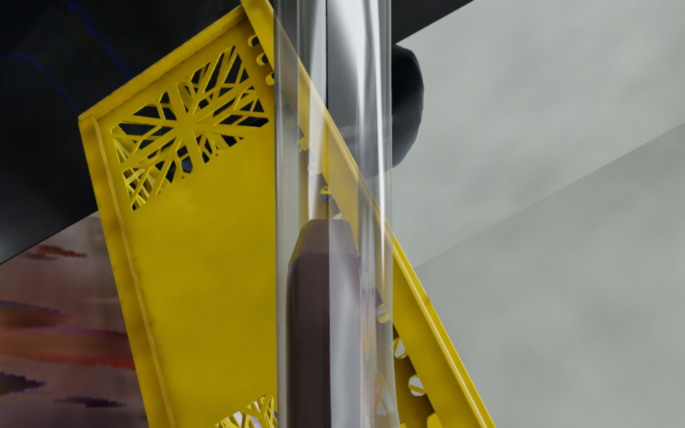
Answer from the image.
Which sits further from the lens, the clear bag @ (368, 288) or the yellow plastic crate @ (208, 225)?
That would be the yellow plastic crate.
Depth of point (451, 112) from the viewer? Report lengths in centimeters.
Roughly 200.9 cm.
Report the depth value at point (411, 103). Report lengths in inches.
Estimated at 29.1 in.
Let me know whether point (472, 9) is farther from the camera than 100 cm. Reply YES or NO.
YES.
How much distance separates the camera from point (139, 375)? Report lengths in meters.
That's 0.350 m.
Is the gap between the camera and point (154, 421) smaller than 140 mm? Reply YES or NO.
NO.
